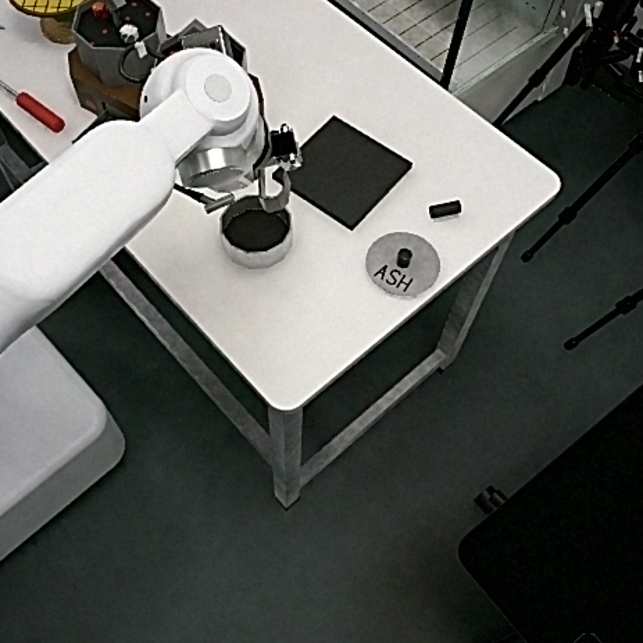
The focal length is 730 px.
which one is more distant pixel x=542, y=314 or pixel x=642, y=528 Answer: pixel x=542, y=314
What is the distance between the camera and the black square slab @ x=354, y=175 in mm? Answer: 1144 mm
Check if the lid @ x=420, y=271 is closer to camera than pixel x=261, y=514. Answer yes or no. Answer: yes
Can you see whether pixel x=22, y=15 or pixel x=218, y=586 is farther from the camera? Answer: pixel x=218, y=586
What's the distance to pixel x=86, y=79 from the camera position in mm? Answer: 1143 mm
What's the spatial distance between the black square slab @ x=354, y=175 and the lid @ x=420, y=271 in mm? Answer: 194 mm
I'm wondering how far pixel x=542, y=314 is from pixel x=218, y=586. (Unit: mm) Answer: 1035 mm
